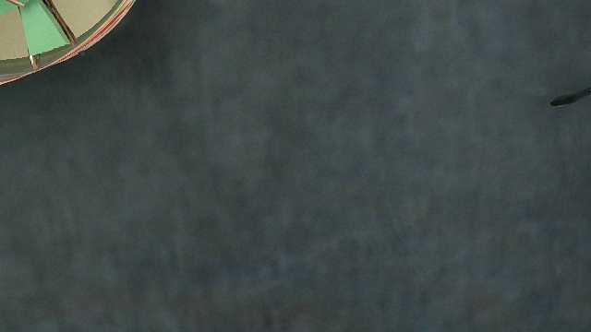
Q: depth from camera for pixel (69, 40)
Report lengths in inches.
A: About 6.1 inches.
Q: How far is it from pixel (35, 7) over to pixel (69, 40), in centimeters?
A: About 1.1 centimeters.
